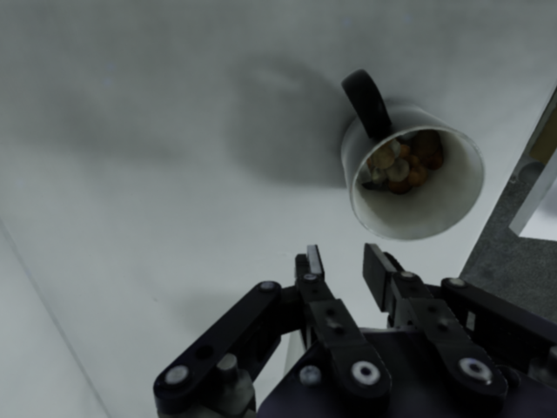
Q: Where do I need to move, side to side and up and down, to be pointing at point column 545, row 24?
A: Right by 16.6 cm and up by 15.3 cm.
Q: Where do I need to move, side to side and up and down, to be pointing at point column 276, row 143?
A: Left by 4.3 cm and up by 6.4 cm.
Q: Relative to the gripper, how far over to the left or right is point column 16, row 200?
A: Left by 35.4 cm.
Q: how far forward must the claw go to be level with point column 545, row 24
A: Approx. 8.7 cm.
Q: If the hand keeps moving straight where it points, how far until the fingertips are level with point column 276, row 143?
A: Approx. 12.9 cm.
Q: What forward distance along the approach axis separates the fingertips from point column 16, row 200?
A: Approx. 17.3 cm.
